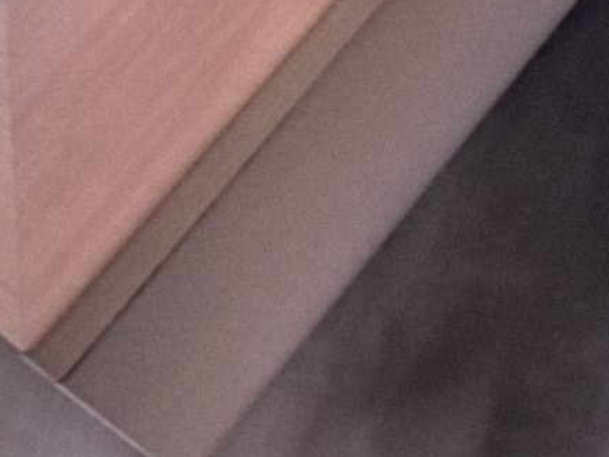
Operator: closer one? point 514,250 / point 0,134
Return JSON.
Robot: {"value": "point 0,134"}
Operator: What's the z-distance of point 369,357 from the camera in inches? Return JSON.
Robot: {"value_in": 7.1}
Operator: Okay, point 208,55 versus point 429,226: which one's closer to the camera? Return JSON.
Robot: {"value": "point 208,55"}
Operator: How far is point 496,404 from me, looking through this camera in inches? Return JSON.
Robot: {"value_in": 7.0}
